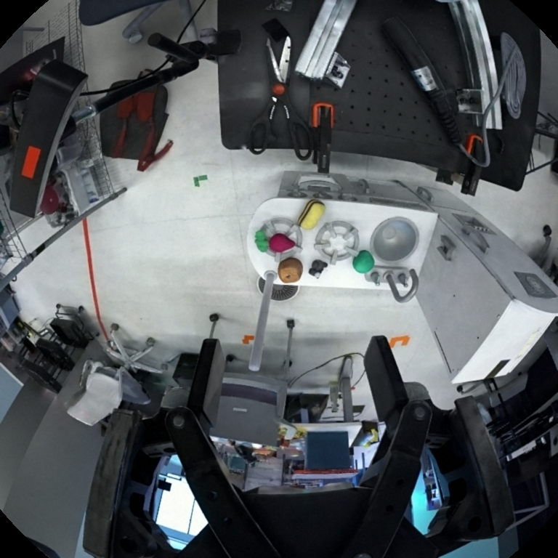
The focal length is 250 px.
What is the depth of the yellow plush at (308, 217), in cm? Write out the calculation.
Physical span ≈ 8.6 cm
Endpoints: (303, 228), (319, 200)
Span in pixels = √((319 - 303)² + (228 - 200)²) = 32 px
Depth = focal length × physical span / span in pixels = 250 × 8.6 / 32 = 67.2 cm
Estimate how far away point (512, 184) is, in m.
0.32
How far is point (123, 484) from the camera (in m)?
0.05
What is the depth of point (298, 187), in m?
0.76
